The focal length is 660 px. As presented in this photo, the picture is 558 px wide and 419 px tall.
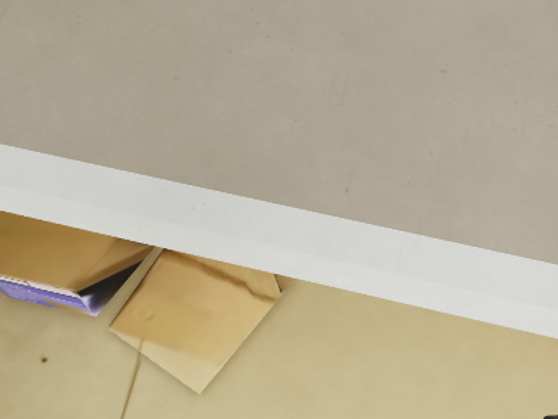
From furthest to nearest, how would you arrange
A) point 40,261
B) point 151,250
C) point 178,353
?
point 151,250, point 178,353, point 40,261

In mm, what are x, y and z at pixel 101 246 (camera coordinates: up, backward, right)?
(-47, -838, -228)

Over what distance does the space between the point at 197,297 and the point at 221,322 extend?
0.163ft

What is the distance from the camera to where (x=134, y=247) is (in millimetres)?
895

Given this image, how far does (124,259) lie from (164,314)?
9.5 cm

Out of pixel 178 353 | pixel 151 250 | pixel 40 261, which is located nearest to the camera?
pixel 40 261

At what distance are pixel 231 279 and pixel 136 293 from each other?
0.440 feet

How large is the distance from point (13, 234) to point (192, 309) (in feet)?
0.841

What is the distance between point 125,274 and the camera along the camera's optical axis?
3.015 feet

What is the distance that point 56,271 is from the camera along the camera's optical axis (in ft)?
2.693

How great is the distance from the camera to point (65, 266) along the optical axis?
824 mm

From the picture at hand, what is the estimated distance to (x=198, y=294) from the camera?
918mm

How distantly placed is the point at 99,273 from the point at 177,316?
12.6 centimetres

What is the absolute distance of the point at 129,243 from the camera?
876 millimetres

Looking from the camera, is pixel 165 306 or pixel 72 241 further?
pixel 165 306

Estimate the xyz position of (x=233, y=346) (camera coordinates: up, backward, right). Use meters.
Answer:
(-0.185, -0.886, -0.062)

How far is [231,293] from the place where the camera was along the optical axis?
36.21 inches

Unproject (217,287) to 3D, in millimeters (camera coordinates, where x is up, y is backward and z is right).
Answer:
(-110, -923, -87)

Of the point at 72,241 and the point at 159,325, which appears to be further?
the point at 159,325

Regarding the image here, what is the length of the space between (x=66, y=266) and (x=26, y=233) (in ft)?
0.244

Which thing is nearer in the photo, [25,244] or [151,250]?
[25,244]

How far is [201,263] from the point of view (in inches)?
36.99

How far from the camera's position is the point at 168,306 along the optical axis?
2.985 feet
